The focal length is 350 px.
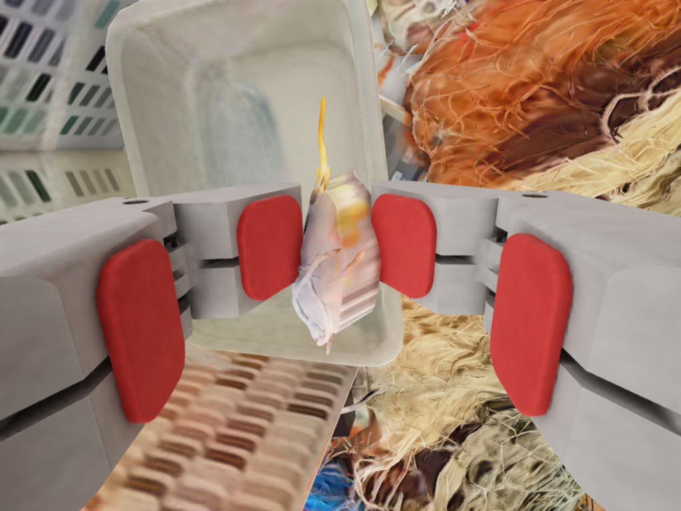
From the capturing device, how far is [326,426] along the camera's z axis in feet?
0.907

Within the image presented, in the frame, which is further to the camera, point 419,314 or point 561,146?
point 419,314

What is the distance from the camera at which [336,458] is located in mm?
401

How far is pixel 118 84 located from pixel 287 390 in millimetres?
274

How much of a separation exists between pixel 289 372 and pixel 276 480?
116 millimetres

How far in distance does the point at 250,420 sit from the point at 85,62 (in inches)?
12.58

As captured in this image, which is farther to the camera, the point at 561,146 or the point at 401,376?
the point at 401,376

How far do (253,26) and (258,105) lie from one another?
6.7cm

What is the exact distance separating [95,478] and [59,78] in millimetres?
348

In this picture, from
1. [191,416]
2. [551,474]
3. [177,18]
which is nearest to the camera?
[177,18]

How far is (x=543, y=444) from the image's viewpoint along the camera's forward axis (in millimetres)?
328

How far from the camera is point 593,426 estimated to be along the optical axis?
1.95 inches

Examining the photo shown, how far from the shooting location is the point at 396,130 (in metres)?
0.299

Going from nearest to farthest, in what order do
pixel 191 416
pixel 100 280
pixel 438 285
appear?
pixel 100 280 < pixel 438 285 < pixel 191 416

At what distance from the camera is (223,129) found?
317 millimetres

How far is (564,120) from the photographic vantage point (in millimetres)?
257

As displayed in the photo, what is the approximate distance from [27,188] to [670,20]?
1.719 feet

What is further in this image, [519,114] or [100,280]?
[519,114]

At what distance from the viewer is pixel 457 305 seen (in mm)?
102

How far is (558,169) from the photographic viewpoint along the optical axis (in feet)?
0.883

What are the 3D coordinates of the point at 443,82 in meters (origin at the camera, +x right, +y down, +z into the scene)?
(0.083, -0.139, 0.285)

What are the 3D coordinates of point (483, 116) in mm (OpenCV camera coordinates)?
(113, -110, 279)

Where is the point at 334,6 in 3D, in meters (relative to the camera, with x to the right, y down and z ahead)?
(-0.004, -0.152, 0.215)
